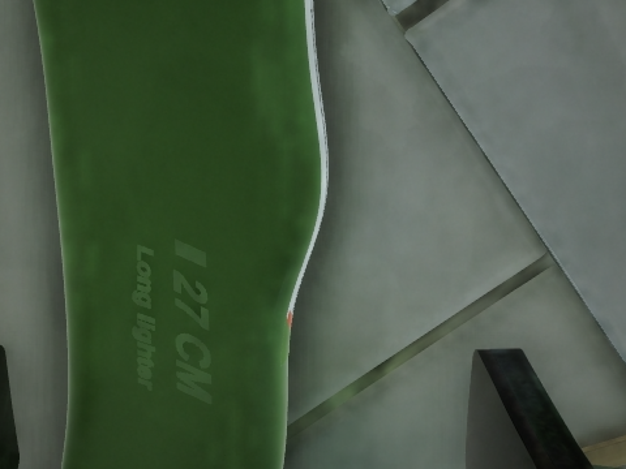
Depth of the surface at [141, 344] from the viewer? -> 120 millimetres
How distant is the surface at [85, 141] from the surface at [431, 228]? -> 60 millimetres
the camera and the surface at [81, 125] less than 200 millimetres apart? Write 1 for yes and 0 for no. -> 1
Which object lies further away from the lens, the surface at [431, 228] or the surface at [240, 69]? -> the surface at [431, 228]
